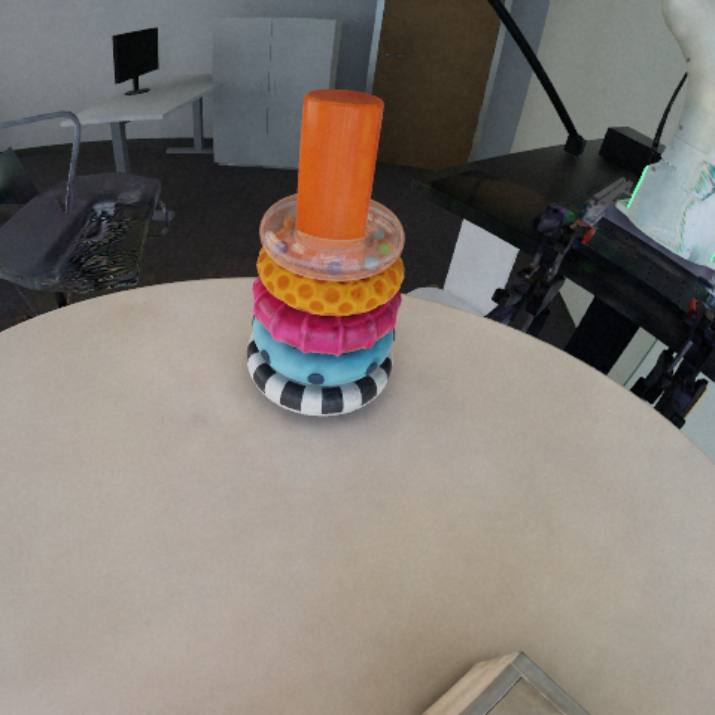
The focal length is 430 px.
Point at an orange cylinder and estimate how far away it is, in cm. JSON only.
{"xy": [337, 148], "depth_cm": 18.6}
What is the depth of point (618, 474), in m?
0.277
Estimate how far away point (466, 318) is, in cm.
38.4
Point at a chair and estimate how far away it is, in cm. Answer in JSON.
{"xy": [99, 215], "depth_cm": 108.8}
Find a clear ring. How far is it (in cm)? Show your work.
Position in the image: (377, 246)
Edge pixels: (259, 233), (403, 244)
Size in pixels = sqrt((403 - 259)^2 + (244 - 233)^2) = 144 px
Actual size ≈ 7.8 cm
Distance from the camera = focal length * actual size / size in pixels = 430 * 7.8 / 144 = 23.3 cm
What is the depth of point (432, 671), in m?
0.179
